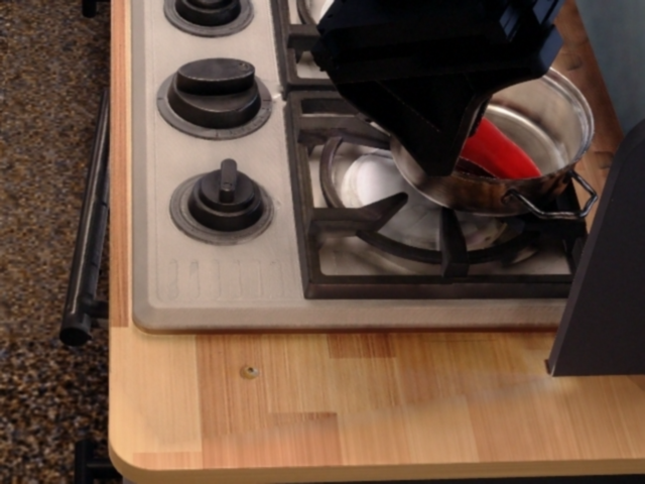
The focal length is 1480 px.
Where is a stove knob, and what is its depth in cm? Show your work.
Position in the image: (213, 209)
Opposite edges: (202, 177), (249, 226)
Size in the image = sqrt((249 - 202)^2 + (226 - 177)^2) = 68 px
Actual size: about 3.2 cm
Depth = focal length * actual size / size in the image = 1480 * 3.2 / 68 = 69.6 cm
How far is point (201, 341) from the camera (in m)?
0.662
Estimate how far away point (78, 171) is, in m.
1.506
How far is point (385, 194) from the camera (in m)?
0.714
